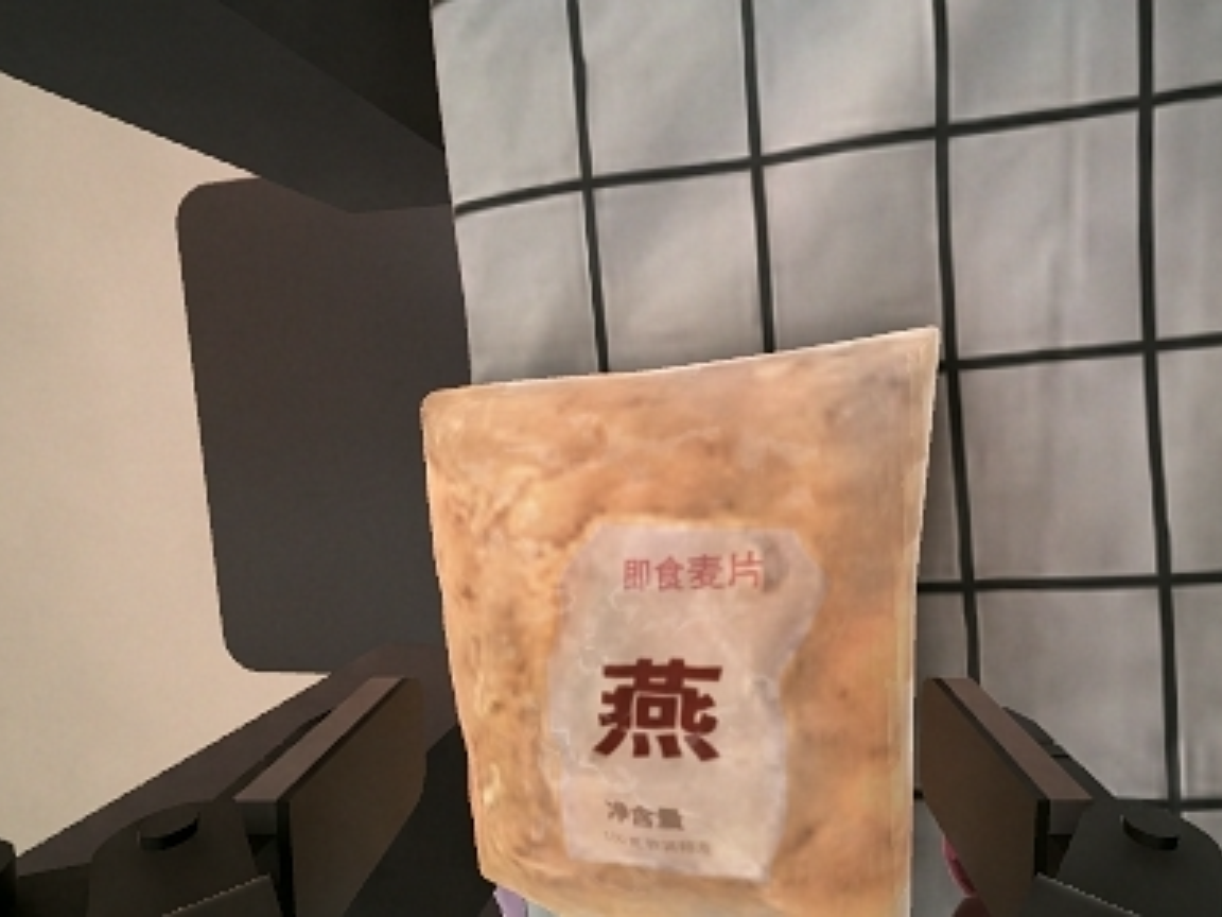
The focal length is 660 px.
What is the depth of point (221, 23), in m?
0.274
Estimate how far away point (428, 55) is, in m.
0.403
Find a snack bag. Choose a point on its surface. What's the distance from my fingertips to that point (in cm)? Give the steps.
Where the fingertips would meet: pixel (673, 714), depth ≈ 11.9 cm
Snack bag: pixel (634, 711), depth ≈ 12.9 cm
Forward = object depth − fingertip depth = 12.9 − 11.9 = 1.0 cm
Right of the fingertips ≈ -0.8 cm
Down from the fingertips ≈ 0.3 cm
Total distance = √(forward² + right² + down²) = √(1.0² + (-0.8)² + 0.3²) = 1.3 cm
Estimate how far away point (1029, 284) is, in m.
0.140
